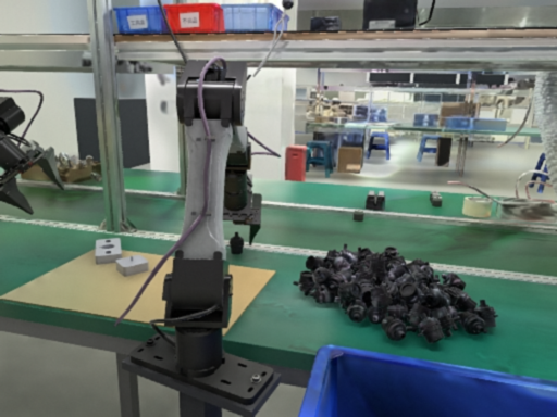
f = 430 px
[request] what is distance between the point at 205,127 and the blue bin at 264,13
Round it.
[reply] about 0.52 metres
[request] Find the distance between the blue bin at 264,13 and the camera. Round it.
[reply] about 0.98 metres
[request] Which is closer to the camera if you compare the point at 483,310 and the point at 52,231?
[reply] the point at 483,310
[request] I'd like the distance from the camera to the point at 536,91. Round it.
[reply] about 1.26 metres
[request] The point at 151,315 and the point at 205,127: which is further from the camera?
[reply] the point at 151,315
